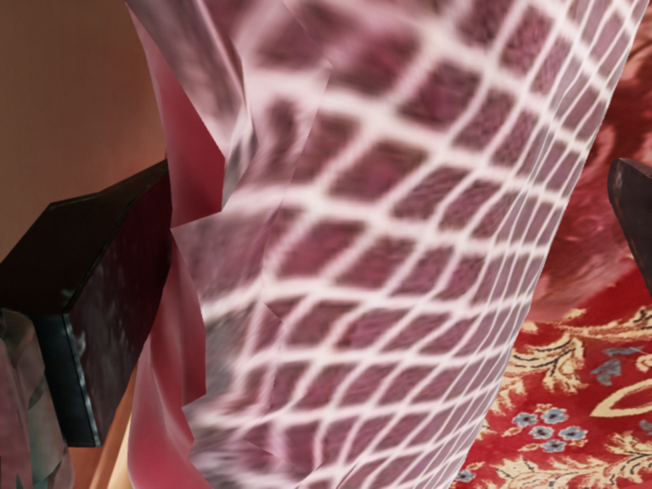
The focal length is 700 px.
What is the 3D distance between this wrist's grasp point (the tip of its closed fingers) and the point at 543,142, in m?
0.029

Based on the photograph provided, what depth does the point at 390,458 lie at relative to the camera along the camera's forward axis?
16.0cm

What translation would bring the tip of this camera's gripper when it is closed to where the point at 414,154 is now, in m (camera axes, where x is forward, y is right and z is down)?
(-0.037, -0.001, 0.004)

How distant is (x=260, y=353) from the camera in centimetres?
10.5

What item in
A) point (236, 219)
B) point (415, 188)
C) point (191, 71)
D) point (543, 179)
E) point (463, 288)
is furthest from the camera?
point (543, 179)

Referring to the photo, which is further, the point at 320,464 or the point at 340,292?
the point at 320,464

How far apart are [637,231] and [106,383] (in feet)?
0.281

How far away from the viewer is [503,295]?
0.159 m

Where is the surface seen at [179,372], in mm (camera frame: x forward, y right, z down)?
(141, -30, 26)

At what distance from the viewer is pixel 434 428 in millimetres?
165

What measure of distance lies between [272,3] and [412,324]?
7.1 centimetres

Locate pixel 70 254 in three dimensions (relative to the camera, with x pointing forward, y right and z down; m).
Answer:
(0.085, -0.031, 0.001)

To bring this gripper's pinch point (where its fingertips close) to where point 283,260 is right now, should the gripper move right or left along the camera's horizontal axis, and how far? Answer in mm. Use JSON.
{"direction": "left", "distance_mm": 19}

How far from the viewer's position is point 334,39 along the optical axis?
79 mm

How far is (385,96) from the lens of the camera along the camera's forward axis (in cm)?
8.8

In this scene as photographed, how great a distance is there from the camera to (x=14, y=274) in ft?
0.268

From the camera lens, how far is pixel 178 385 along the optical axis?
147mm

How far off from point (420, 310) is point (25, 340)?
7.3 cm

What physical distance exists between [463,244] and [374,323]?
2.2cm

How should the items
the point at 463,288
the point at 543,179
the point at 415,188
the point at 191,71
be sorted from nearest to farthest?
the point at 191,71 < the point at 415,188 < the point at 463,288 < the point at 543,179

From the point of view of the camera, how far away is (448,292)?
0.127 metres

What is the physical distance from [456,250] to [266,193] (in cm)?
5.0

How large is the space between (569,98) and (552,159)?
17mm

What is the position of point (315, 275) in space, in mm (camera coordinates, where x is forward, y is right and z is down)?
(101, -2, 5)

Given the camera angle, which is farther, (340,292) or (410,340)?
(410,340)

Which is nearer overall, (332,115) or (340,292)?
(332,115)

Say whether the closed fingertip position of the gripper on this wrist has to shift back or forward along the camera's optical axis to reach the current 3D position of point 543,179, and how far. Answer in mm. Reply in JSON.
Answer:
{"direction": "forward", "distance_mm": 24}
